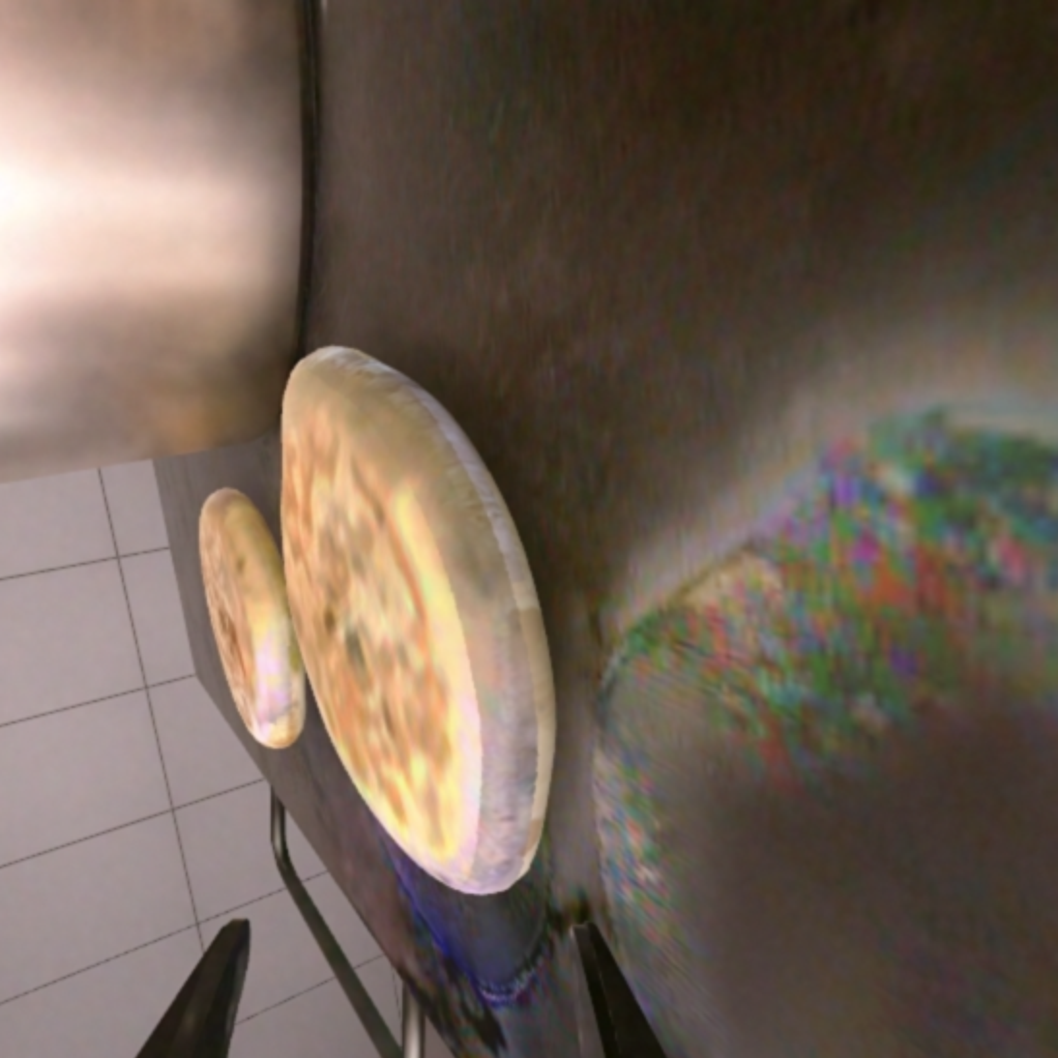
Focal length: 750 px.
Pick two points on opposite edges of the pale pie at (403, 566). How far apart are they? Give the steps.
True size ≈ 11.9 cm
Edges: (349, 348), (486, 893)
Size in the image = √((486 - 349)² + (893 - 348)²) = 562 px
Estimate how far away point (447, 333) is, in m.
0.160
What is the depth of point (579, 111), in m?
0.112
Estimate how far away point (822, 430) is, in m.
0.087
